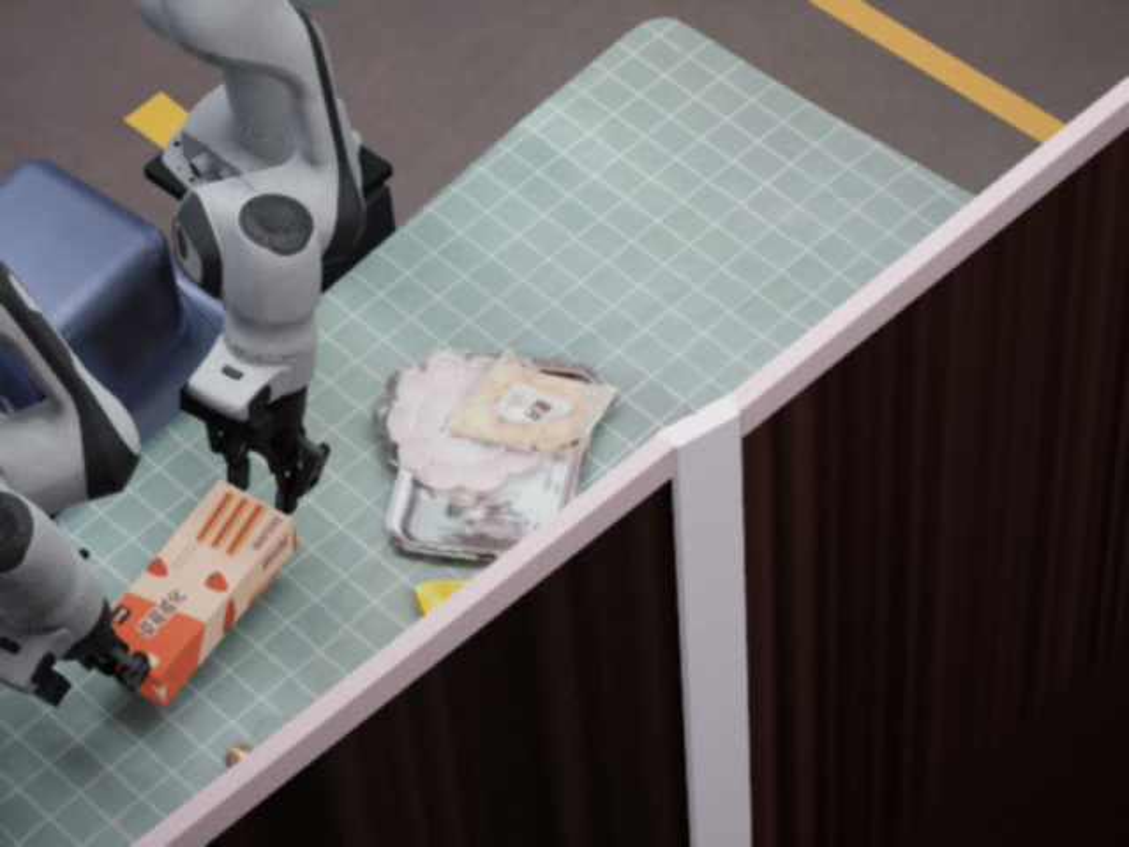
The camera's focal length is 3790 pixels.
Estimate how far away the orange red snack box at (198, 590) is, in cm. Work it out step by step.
True size: about 9.7 cm
Endpoints: (156, 555), (235, 621)
Size in the image = sqrt((235 - 156)^2 + (621 - 555)^2) = 103 px
Depth = focal length * true size / size in the image = 3790 * 9.7 / 103 = 356.9 cm
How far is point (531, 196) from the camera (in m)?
3.98
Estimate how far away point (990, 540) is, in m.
2.96
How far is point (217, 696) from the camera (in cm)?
362.4
